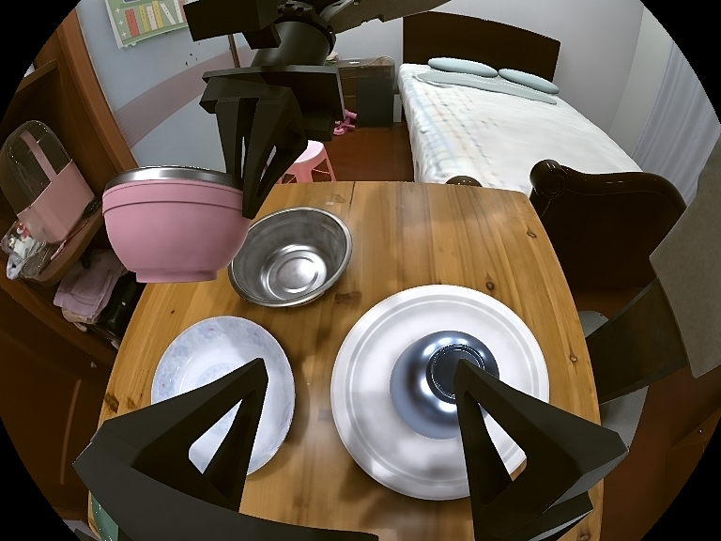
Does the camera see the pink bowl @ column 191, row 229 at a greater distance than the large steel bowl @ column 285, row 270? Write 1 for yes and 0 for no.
0

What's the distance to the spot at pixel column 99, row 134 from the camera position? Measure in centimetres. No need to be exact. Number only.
36

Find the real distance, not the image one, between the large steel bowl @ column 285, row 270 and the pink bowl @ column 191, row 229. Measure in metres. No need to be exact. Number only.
0.22

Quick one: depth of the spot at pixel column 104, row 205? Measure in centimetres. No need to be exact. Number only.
11

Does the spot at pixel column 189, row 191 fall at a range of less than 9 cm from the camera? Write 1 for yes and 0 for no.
0

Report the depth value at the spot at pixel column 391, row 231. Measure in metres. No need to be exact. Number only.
0.39

